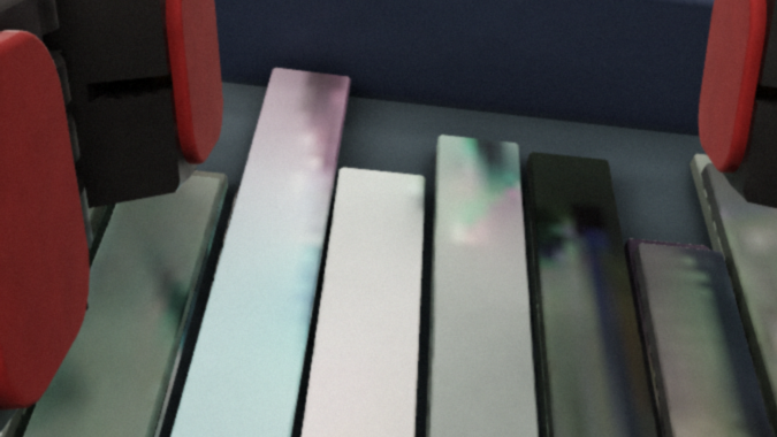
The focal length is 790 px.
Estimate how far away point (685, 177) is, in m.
0.254
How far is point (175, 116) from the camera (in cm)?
13.4
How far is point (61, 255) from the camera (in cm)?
8.5
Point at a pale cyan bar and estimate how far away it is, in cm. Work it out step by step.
Position in the image: (234, 370)
Opposite edges: (209, 294), (310, 322)
Span in the image = √((310 − 209)² + (322 − 294)²) = 105 px
Physical span ≈ 2.5 cm
Distance = focal length × physical span ÷ span in the image = 790 × 2.5 ÷ 105 = 18.8 cm
